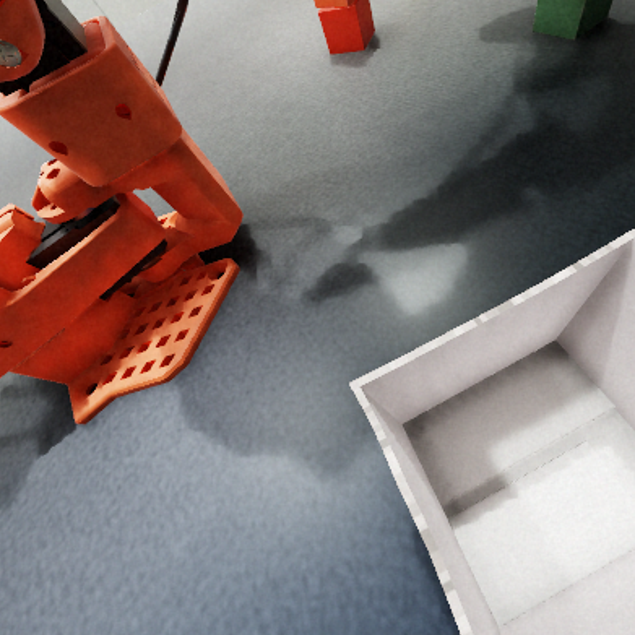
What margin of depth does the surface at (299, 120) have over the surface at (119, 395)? 3.9 cm
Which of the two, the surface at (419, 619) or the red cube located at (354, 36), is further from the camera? the red cube located at (354, 36)
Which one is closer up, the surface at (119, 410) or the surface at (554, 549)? the surface at (554, 549)
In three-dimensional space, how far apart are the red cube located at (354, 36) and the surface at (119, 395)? 26.3 cm
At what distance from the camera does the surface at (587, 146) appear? 11.3 cm
